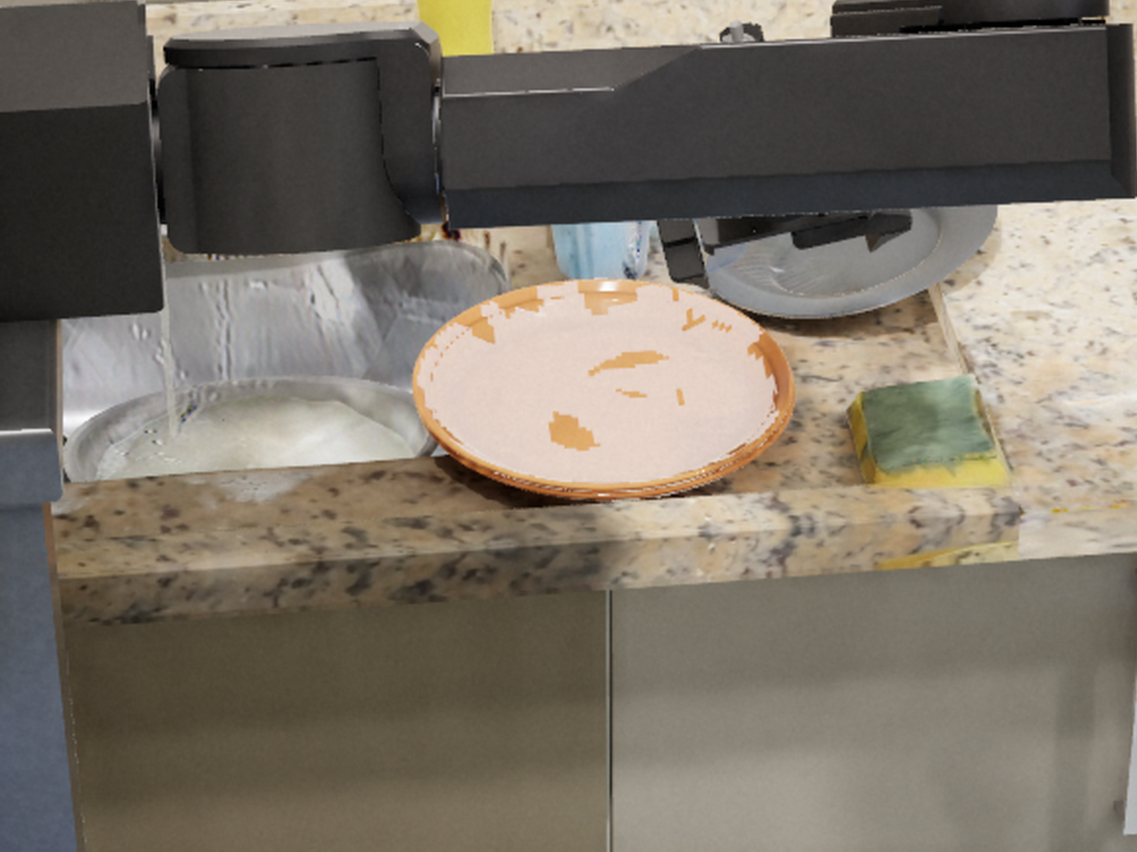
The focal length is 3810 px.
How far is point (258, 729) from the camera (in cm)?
247.5
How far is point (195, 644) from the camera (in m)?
2.432
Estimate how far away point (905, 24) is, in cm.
188.6
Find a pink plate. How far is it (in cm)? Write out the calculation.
Pixel: (595, 374)
Endpoints: (411, 385), (792, 385)
Size in pixels = 792 − 411 = 381 px
Real size ≈ 24.8 cm
Depth = focal length × real size / size in pixels = 3810 × 24.8 / 381 = 248.0 cm
